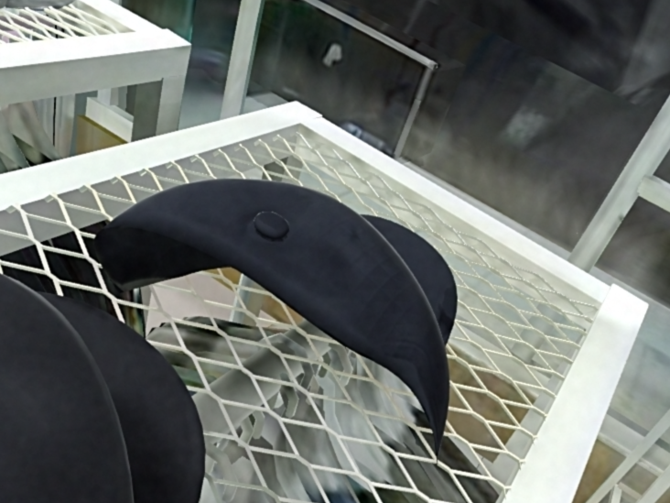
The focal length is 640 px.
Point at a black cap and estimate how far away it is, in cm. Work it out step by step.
Location: (284, 249)
Endpoints: (146, 197), (447, 360)
Apparent size = sqrt((447 - 146)**2 + (360 - 197)**2) = 342 px
Physical size ~ 16.3 cm
Distance from the camera = focal length * physical size / apparent size = 640 * 16.3 / 342 = 30.5 cm
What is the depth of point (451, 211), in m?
0.57
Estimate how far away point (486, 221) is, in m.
0.58
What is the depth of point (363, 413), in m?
0.34
